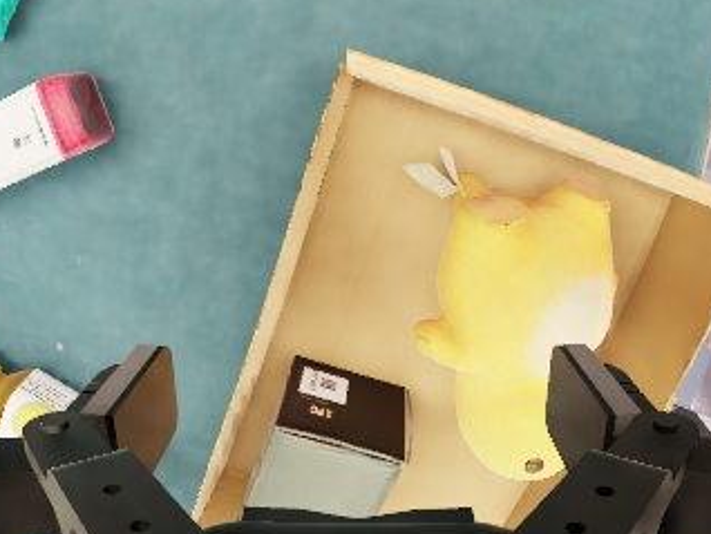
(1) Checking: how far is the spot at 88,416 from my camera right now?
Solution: 4 inches
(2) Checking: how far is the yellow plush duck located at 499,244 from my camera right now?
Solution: 14 inches
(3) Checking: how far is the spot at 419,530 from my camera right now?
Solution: 3 inches
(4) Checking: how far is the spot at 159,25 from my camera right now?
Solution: 17 inches
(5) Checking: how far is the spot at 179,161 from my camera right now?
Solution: 18 inches
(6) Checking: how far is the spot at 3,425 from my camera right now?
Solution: 18 inches
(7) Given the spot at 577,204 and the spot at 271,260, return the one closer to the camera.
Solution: The spot at 577,204
